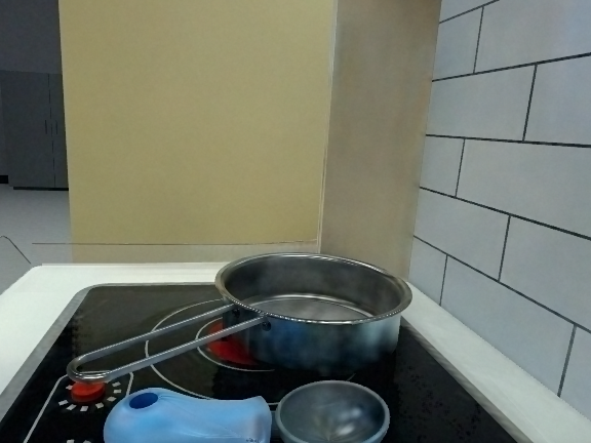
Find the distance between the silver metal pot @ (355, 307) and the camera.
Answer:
around 260 millimetres
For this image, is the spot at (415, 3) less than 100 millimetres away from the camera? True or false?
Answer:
false
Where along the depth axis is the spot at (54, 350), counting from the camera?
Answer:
around 194 millimetres
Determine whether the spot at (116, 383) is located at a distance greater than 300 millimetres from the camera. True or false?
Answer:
false
